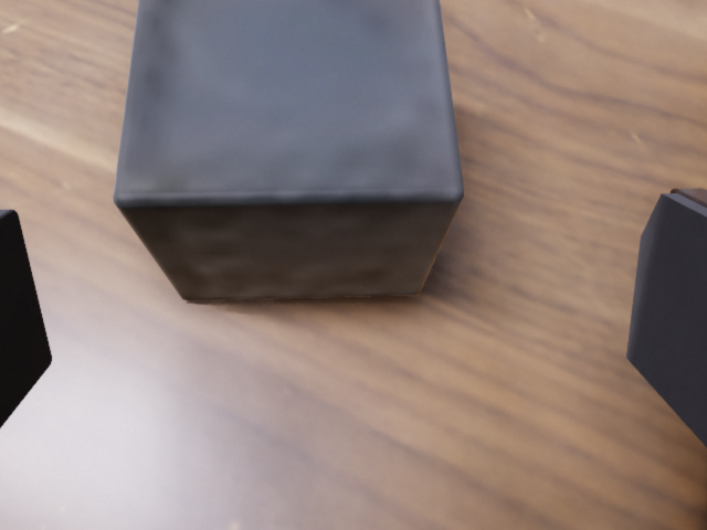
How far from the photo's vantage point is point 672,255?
0.072 m

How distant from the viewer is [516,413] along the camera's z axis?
4.94 inches

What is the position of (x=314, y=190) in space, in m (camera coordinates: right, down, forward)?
(-0.006, -0.012, 0.089)

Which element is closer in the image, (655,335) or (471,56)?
(655,335)

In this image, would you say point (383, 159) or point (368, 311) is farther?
point (368, 311)

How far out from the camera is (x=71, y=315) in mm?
129

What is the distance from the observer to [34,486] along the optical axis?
0.115m

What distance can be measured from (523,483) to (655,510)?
0.089 feet

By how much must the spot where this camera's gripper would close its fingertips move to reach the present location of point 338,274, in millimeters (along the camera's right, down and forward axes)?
(-1, 0, 41)

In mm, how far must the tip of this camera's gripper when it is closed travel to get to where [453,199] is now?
25

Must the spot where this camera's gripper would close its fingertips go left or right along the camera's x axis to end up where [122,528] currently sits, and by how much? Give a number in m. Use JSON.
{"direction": "left", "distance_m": 0.044}

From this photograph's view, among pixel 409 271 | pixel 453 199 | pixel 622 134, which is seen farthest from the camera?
pixel 622 134

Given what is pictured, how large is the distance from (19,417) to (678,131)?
0.174 metres

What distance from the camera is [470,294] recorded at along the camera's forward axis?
0.135 meters

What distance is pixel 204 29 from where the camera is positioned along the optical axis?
10.0 cm

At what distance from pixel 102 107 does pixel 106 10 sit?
0.110ft

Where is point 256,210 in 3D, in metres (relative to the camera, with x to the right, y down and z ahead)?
(-0.015, -0.009, 0.091)

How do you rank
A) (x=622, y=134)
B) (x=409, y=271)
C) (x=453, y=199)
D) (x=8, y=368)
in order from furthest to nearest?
(x=622, y=134), (x=409, y=271), (x=453, y=199), (x=8, y=368)

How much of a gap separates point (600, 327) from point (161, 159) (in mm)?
101

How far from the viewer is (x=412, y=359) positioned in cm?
12.9

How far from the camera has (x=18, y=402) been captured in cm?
7.1

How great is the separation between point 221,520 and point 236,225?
0.200 feet

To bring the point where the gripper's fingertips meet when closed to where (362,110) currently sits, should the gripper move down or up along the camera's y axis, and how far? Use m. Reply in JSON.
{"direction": "up", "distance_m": 0.028}

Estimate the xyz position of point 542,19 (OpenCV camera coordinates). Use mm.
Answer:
(54, -71, 168)

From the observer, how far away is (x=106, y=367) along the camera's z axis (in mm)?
125

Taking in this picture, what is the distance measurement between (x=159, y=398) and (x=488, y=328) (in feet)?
0.243

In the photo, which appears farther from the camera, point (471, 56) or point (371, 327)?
point (471, 56)
